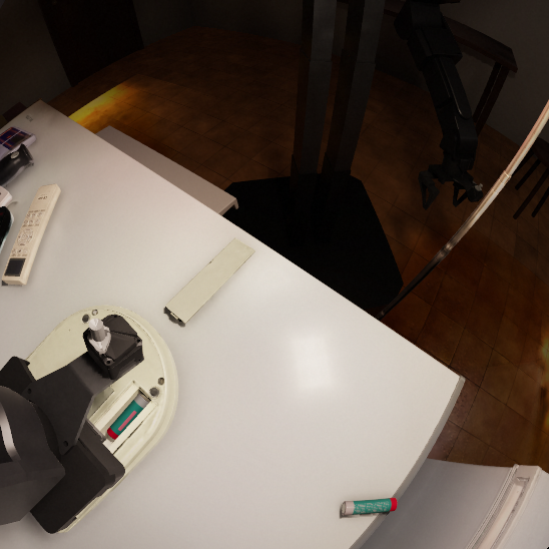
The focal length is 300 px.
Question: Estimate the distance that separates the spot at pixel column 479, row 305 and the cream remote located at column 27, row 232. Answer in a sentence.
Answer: The spot at pixel column 479, row 305 and the cream remote located at column 27, row 232 are 161.8 cm apart.

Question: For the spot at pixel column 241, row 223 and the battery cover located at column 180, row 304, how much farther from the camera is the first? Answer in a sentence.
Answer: Behind the battery cover located at column 180, row 304, at a greater camera distance, sits the spot at pixel column 241, row 223, by 78.6 cm.

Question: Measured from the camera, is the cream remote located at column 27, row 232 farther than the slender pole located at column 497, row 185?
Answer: yes

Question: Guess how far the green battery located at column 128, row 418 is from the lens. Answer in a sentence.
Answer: The distance between the lens and the green battery located at column 128, row 418 is 21.1 cm.

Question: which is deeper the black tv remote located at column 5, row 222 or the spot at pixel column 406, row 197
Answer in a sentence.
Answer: Between the spot at pixel column 406, row 197 and the black tv remote located at column 5, row 222, the one that lies farther from the camera is the spot at pixel column 406, row 197.

